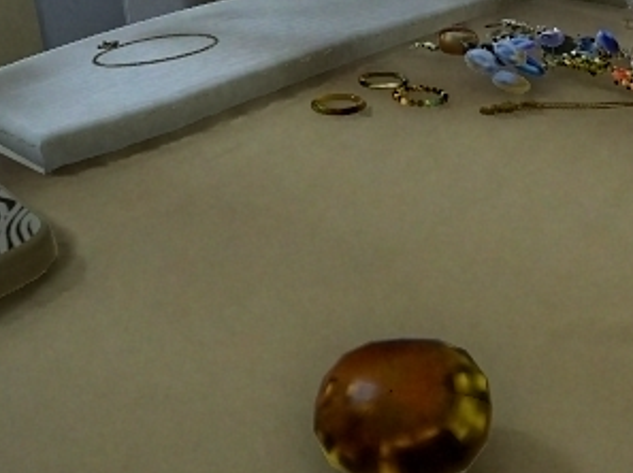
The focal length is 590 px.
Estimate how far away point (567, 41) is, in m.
0.238
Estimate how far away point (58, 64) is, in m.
0.273
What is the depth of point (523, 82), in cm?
21.3
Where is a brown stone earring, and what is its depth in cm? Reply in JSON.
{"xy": [437, 399], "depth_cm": 6.9}
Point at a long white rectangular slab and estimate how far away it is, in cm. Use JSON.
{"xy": [320, 33], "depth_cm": 27.4}
